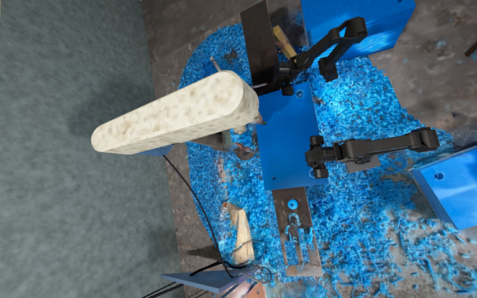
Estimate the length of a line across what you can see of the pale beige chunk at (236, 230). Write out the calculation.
Actual span ≈ 25.7 cm
Opposite edges: (218, 230), (249, 230)
Apparent span = 249 - 218 = 31 px
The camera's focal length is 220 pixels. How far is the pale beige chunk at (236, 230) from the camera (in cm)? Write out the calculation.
Distance = focal length * actual span / apparent span = 220 * 25.7 / 31 = 182.4 cm
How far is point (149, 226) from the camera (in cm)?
189.1
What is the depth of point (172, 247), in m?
2.04
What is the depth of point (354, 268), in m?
1.47
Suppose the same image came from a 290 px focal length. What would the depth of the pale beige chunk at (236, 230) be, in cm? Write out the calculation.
Distance = focal length * actual span / apparent span = 290 * 25.7 / 31 = 240.4 cm
